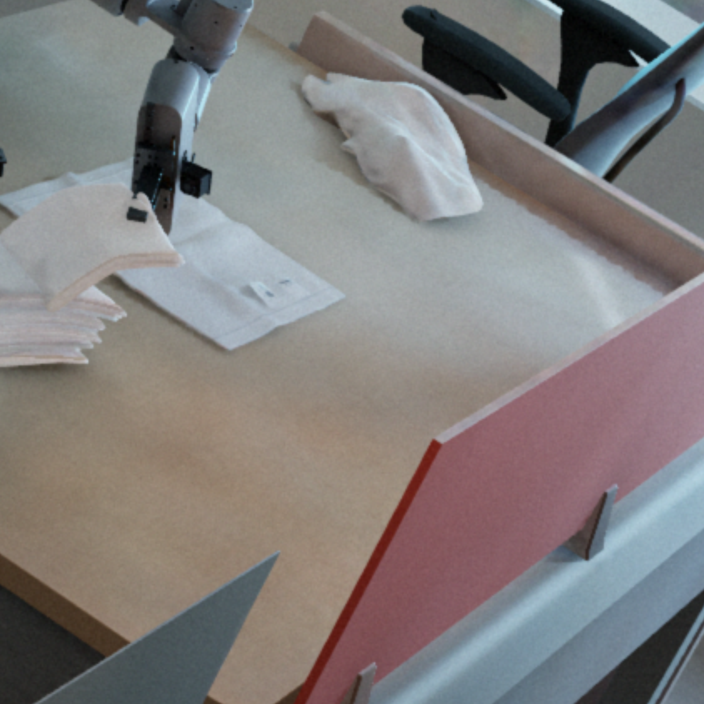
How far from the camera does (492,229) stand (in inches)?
166.04

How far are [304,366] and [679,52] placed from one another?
1.02 m

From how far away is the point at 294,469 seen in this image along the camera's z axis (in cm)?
340.6

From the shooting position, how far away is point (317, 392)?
358.5 cm

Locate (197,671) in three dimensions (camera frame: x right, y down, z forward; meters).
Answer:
(-0.105, 0.217, 2.357)

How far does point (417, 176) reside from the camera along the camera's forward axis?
13.665ft

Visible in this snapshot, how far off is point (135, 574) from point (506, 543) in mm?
330

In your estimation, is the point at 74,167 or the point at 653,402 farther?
the point at 74,167

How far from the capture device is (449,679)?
3.06 m

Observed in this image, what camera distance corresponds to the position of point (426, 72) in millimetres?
4437

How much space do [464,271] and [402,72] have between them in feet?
1.47

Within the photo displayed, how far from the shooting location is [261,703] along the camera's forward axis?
298.2 cm

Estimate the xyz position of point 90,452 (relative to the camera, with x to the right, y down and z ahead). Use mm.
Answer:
(-244, 94, 3247)

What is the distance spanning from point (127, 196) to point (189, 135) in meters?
0.13

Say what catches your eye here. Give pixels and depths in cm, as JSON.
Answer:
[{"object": "office chair", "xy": [442, 35], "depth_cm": 455.0}, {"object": "folded white towel", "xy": [50, 244], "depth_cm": 336.0}]

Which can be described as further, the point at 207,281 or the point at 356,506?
the point at 207,281

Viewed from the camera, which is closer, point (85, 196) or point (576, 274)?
point (85, 196)

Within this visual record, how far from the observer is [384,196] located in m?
4.16
